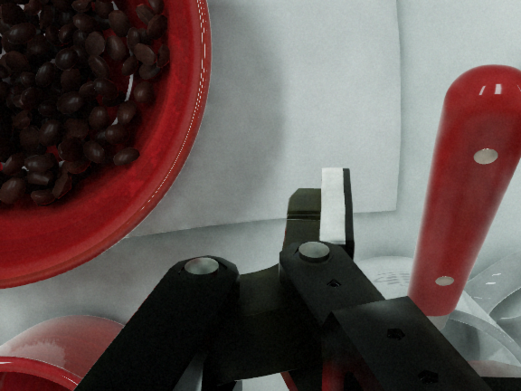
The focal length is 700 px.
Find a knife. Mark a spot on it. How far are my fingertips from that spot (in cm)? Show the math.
Where the fingertips would meet: at (458, 205), depth ≈ 17.0 cm
Knife: at (464, 205), depth ≈ 14.8 cm
Ahead = object depth - fingertip depth = 14.8 - 17.0 = -2.2 cm
Right of the fingertips ≈ -0.2 cm
Down from the fingertips ≈ 0.0 cm
Straight-line distance = sqrt(ahead^2 + right^2 + down^2) = sqrt((-2.2)^2 + (-0.2)^2 + 0.0^2) = 2.2 cm
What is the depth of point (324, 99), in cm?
29.2
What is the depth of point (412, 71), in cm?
29.7
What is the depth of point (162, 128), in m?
0.265
